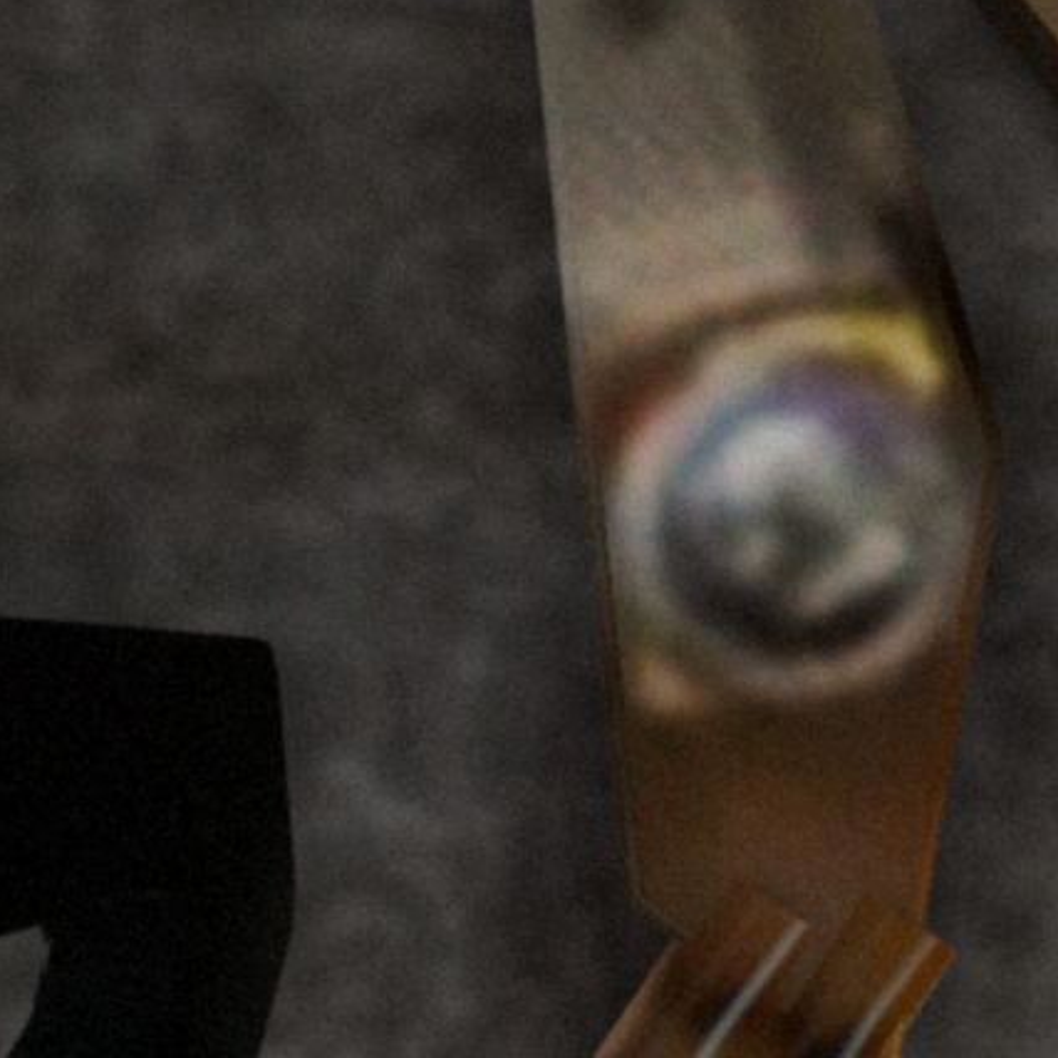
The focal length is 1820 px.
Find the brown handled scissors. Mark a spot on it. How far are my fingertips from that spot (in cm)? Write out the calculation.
Where the fingertips would meet: pixel (773, 776), depth ≈ 8.6 cm
Brown handled scissors: pixel (747, 677), depth ≈ 9.1 cm
Forward = object depth − fingertip depth = 9.1 − 8.6 = 0.5 cm
Right of the fingertips ≈ -0.1 cm
Down from the fingertips ≈ -0.4 cm
Total distance = √(forward² + right² + down²) = √(0.5² + (-0.1)² + (-0.4)²) = 0.6 cm
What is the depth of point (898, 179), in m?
0.09
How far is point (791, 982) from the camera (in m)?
0.09
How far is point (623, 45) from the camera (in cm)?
9.5
